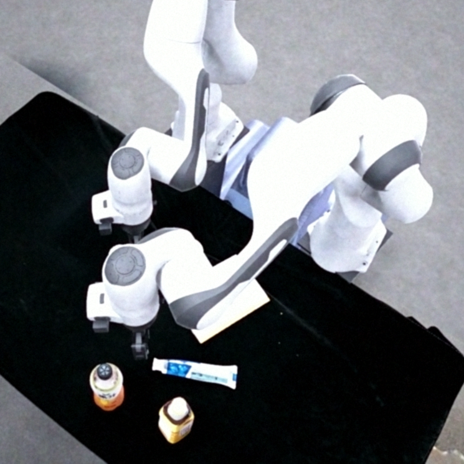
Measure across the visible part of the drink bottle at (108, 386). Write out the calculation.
True size ~ 6.5 cm
Opposite edges: (92, 388), (122, 386)
Apparent size = sqrt((122 - 92)**2 + (388 - 386)**2) = 30 px
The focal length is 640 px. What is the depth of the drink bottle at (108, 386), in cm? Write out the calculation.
Distance = focal length * true size / apparent size = 640 * 6.5 / 30 = 138.7 cm
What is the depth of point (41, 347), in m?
1.51
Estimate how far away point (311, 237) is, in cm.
167.0
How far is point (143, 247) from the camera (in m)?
1.04
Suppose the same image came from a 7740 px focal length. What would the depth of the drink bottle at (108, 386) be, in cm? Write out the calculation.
Distance = focal length * true size / apparent size = 7740 * 6.5 / 30 = 1677.0 cm
